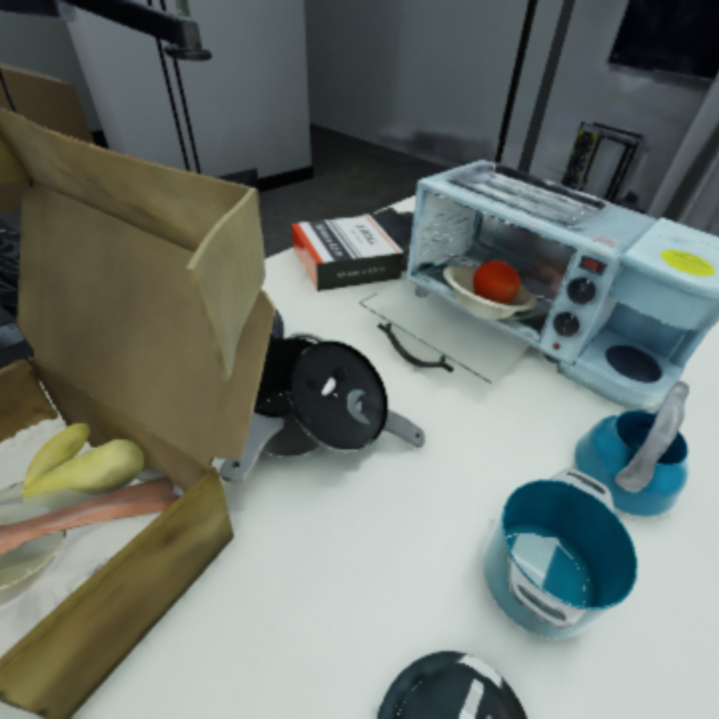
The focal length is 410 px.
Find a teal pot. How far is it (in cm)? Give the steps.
Location: (570, 576)
Endpoints: (487, 587), (624, 525)
Span in pixels = √((624 - 487)² + (587 - 525)²) = 150 px
Real span ≈ 13.4 cm
Distance from the camera = focal length · real span / span in pixels = 410 · 13.4 / 150 = 36.6 cm
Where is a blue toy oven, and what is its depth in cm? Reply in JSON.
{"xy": [624, 276], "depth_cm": 50.9}
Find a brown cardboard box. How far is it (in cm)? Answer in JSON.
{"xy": [160, 314], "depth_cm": 32.2}
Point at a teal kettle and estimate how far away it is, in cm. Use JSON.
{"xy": [628, 468], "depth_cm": 43.2}
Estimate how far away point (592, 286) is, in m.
0.528
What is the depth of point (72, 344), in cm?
36.4
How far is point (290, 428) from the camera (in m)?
0.430
